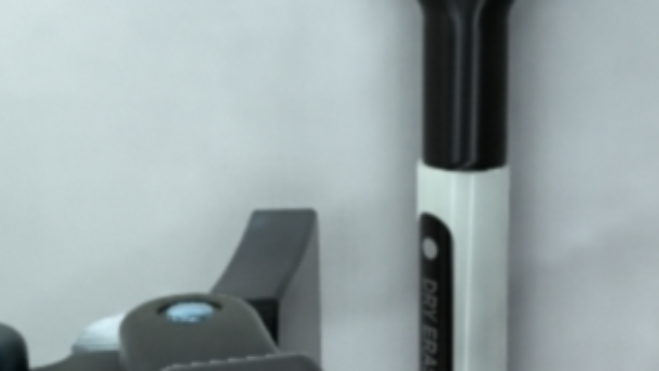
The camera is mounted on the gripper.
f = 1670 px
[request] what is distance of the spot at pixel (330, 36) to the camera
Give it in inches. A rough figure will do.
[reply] About 8 inches.
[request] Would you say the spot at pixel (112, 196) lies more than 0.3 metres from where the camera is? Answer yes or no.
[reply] No
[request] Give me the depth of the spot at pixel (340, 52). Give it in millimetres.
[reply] That's 196 millimetres.
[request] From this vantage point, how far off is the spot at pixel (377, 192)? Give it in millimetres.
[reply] Depth: 200 millimetres.
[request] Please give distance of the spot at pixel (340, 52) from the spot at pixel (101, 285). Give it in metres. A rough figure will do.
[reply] Close to 0.04 metres.
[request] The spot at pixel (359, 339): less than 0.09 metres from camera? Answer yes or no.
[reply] No
